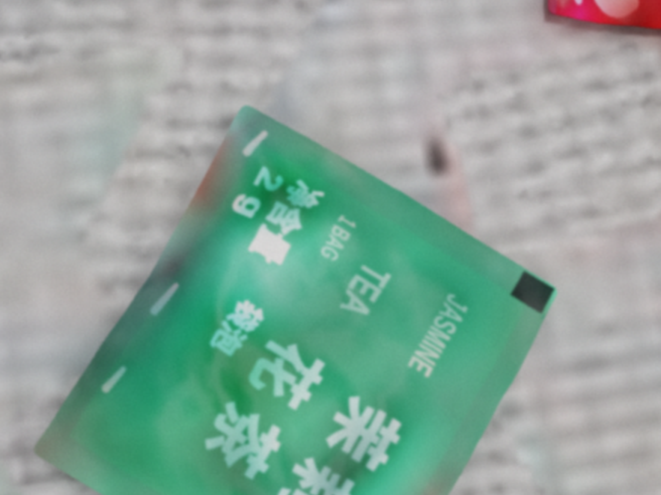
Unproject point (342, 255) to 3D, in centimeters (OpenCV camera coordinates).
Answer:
(0.3, 0.2, 30.9)

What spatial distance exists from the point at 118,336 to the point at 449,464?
0.084 metres

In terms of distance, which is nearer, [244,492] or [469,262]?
[244,492]

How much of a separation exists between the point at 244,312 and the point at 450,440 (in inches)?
2.29

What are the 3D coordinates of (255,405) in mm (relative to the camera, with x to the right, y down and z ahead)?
(-18, 37, 299)

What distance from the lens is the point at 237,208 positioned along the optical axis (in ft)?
1.018

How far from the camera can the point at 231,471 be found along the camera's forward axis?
296 millimetres

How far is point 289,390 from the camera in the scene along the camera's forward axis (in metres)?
0.300

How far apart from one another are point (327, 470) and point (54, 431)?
0.207 ft

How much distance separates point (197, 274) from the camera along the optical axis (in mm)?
305

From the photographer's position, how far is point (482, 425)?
0.308 meters

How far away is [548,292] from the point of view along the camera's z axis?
31.6 cm

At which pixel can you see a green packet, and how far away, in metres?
(285,375), 0.301 metres

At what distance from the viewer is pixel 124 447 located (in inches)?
11.59

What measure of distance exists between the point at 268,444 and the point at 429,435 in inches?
1.52

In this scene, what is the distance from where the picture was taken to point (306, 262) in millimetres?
308
